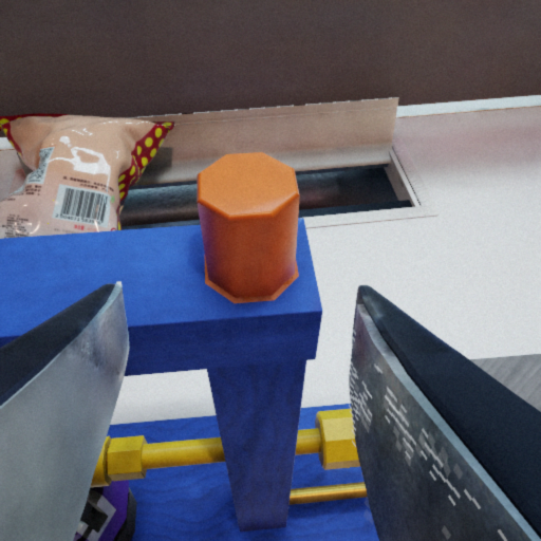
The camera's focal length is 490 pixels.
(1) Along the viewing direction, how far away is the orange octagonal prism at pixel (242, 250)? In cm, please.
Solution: Its depth is about 9.7 cm.
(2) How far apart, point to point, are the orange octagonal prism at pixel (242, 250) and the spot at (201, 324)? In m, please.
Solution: They're about 0.021 m apart.
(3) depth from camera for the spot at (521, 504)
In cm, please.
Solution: It's roughly 3.5 cm from the lens.
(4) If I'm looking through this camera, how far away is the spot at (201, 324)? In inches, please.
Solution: I'd estimate 4.2 in.
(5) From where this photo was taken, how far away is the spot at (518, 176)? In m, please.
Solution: Close to 0.487 m.
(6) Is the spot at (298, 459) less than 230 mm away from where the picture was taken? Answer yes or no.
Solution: no
